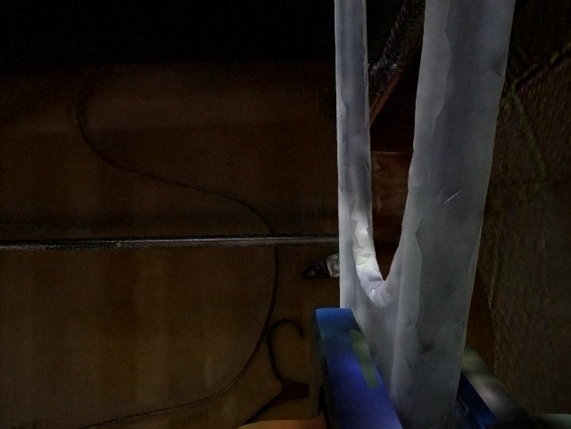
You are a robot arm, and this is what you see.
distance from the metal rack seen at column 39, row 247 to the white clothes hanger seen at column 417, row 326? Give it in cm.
Somewhere around 66.5 cm.
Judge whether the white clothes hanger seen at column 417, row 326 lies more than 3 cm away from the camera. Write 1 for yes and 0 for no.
1
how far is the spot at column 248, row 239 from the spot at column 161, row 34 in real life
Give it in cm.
I'd say 31.5 cm.
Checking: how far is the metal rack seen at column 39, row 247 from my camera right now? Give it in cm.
61.9 cm from the camera.
